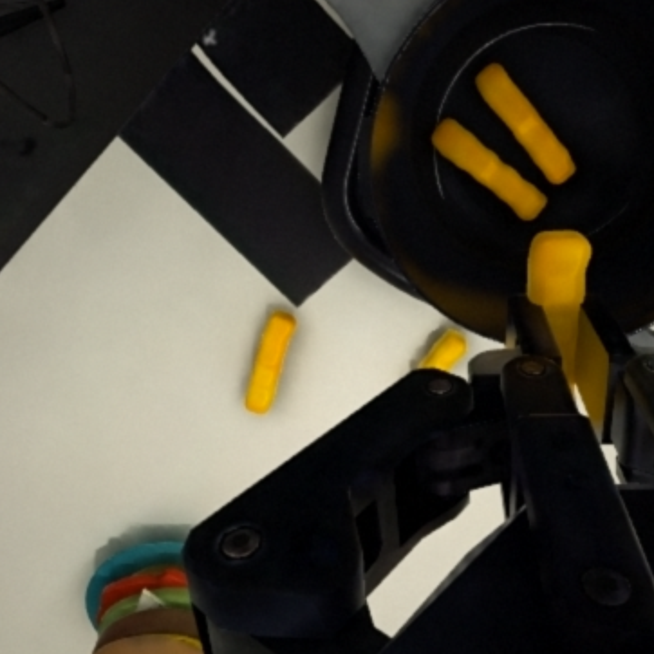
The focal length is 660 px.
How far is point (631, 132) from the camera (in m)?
0.266
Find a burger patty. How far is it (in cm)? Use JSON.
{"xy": [176, 622], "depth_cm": 32.6}
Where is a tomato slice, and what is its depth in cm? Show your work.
Location: (109, 593)
Endpoints: (99, 608), (179, 571)
Apparent size = sqrt((179 - 99)^2 + (608 - 571)^2) = 88 px
True size: about 4.8 cm
Distance from the camera = focal length * true size / apparent size = 660 * 4.8 / 88 = 36.0 cm
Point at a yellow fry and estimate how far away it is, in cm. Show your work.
Location: (470, 158)
Endpoints: (437, 128), (540, 211)
Apparent size = sqrt((540 - 437)^2 + (211 - 128)^2) = 132 px
True size: about 5.3 cm
Distance from the camera = focal length * true size / apparent size = 660 * 5.3 / 132 = 26.5 cm
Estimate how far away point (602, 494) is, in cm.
8.6
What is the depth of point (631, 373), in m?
0.125
